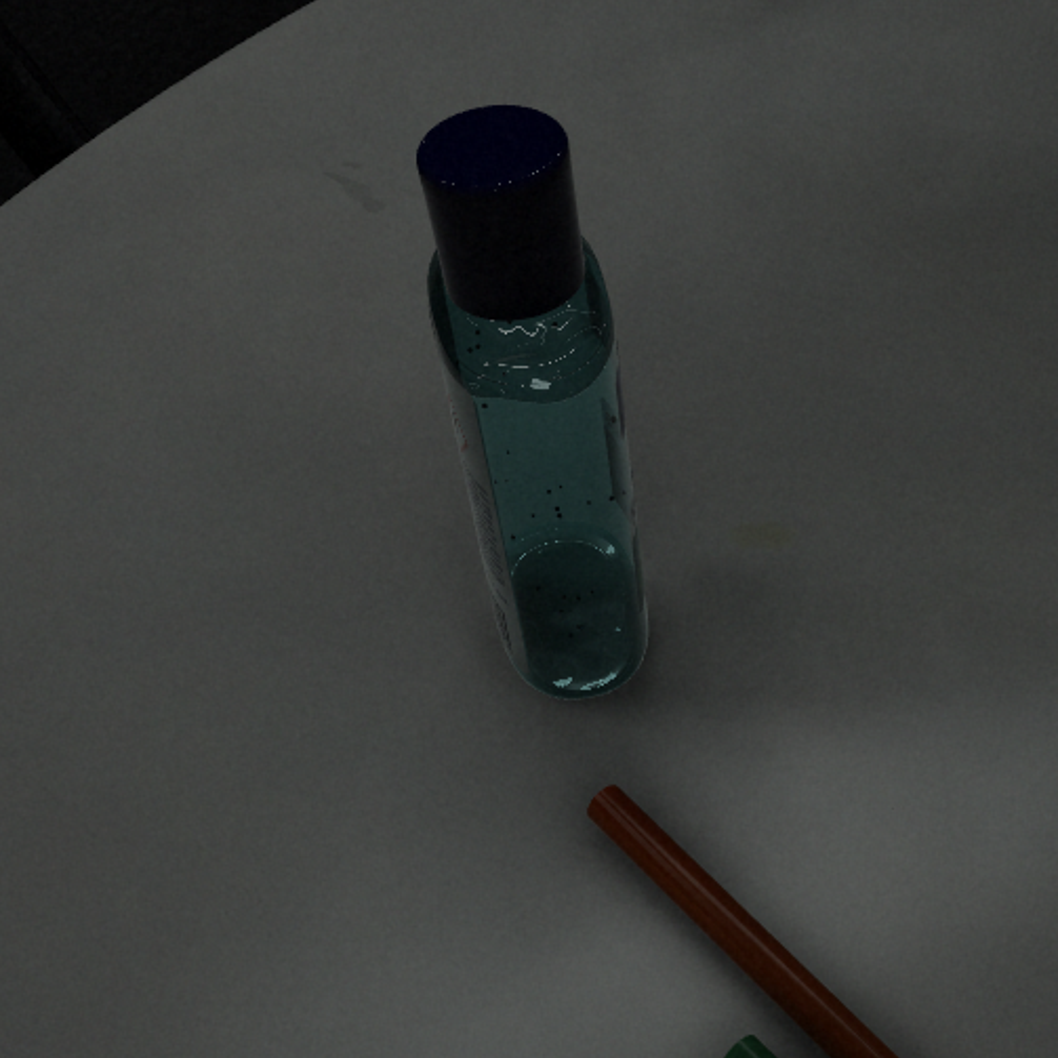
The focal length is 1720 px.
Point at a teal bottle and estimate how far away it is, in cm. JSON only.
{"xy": [550, 621], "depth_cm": 32.3}
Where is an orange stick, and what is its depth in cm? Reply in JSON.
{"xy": [638, 840], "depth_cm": 31.1}
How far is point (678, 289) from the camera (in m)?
0.431
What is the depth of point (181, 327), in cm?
42.8
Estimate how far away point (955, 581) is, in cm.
36.1
